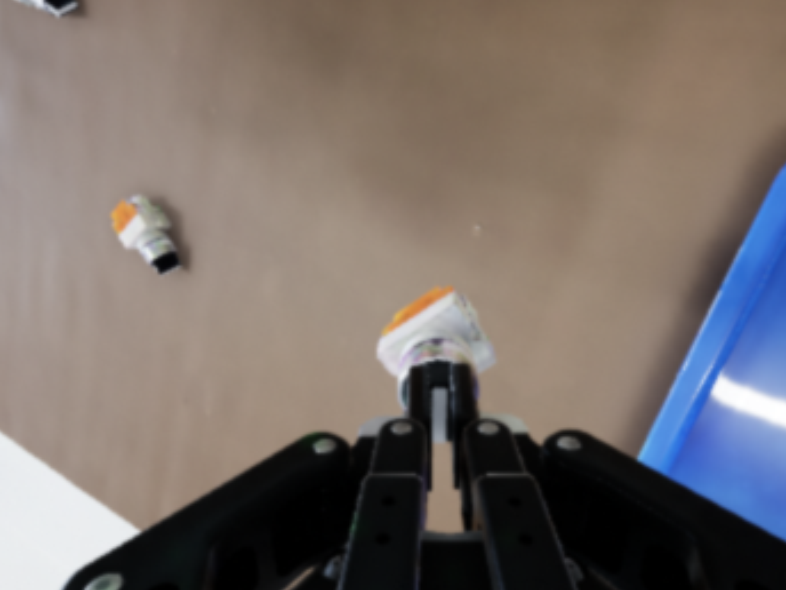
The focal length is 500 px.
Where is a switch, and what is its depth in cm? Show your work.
Position in the image: (133, 218)
Edges: (126, 199), (169, 271)
Size in the image = sqrt((169 - 126)^2 + (271 - 199)^2) = 84 px
Real size ≈ 7.8 cm
Depth = focal length * real size / size in the image = 500 * 7.8 / 84 = 46.4 cm
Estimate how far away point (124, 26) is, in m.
0.472
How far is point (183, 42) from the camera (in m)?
0.450
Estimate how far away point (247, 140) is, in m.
0.442
